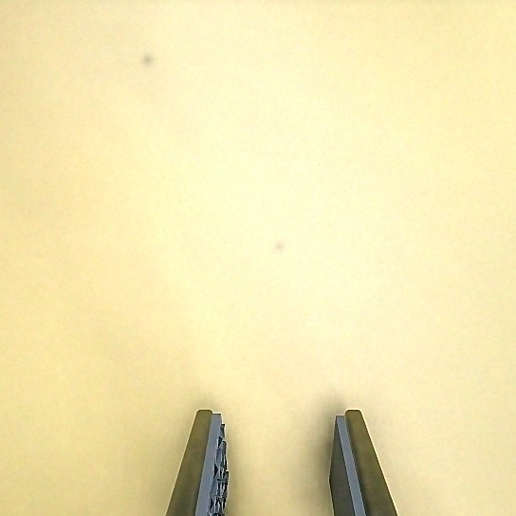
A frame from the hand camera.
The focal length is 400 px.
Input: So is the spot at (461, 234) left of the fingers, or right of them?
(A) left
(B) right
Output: B
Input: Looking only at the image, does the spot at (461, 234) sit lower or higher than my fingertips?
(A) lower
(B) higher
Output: B
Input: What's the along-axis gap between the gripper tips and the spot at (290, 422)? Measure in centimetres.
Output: 0.8 cm
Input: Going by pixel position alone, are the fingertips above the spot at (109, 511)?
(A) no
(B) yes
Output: B
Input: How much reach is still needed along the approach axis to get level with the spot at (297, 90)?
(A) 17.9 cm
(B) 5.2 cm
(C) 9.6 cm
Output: B
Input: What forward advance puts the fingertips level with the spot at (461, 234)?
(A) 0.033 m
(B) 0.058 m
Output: A
